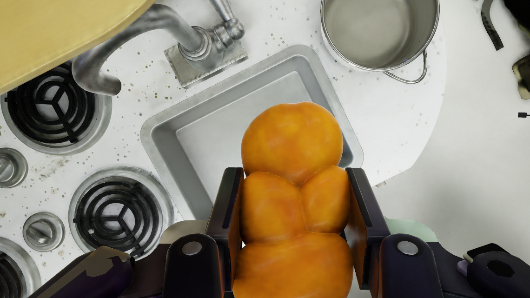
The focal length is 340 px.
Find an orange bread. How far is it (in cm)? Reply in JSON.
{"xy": [278, 187], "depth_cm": 11.0}
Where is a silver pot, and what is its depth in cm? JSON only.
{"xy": [380, 34], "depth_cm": 43.8}
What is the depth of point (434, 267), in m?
0.075
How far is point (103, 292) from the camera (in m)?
0.070
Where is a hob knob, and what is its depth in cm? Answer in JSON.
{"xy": [2, 168], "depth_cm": 43.1}
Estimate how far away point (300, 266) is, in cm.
10.0
